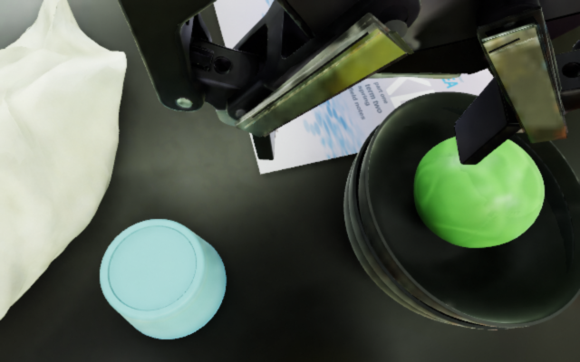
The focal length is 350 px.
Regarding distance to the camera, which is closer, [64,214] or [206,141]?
[64,214]

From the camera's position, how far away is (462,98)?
0.268 meters

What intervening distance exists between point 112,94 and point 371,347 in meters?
0.291

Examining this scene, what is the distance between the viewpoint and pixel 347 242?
0.300 meters

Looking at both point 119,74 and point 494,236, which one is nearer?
point 494,236

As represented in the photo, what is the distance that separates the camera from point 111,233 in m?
0.273

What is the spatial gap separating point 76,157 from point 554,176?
1.158 feet

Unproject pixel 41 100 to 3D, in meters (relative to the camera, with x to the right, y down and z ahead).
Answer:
(-0.165, -0.054, 0.230)

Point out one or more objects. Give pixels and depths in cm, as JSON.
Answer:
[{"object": "green ball", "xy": [472, 196], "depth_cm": 21.3}, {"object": "black bowl", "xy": [347, 218], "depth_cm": 25.2}, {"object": "blue cup", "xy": [151, 255], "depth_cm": 19.3}]

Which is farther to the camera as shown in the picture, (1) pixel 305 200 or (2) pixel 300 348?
(1) pixel 305 200

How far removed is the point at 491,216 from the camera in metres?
0.212

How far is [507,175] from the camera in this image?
208 millimetres

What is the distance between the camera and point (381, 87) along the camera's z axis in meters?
0.370

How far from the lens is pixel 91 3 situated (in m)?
0.357

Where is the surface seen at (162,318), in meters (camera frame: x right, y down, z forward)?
(-0.068, 0.073, 0.183)

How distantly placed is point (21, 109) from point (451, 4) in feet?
0.832

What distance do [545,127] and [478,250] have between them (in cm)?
20.6

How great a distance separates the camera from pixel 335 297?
0.280 meters
